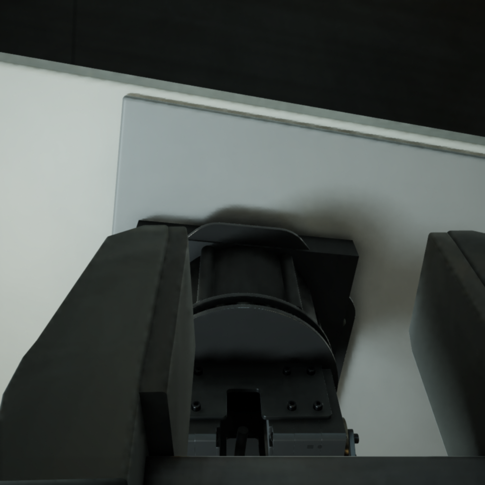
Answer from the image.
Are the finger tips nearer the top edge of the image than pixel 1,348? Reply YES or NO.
YES.

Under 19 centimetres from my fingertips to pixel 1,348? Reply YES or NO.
NO

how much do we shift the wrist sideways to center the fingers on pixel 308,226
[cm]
Close to 3.1 centimetres right.

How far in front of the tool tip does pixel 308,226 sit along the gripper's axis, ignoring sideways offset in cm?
Around 22.4 centimetres forward.

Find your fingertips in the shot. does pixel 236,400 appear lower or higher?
In the shot, pixel 236,400 appears lower than the fingertips.

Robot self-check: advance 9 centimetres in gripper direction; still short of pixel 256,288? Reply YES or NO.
YES

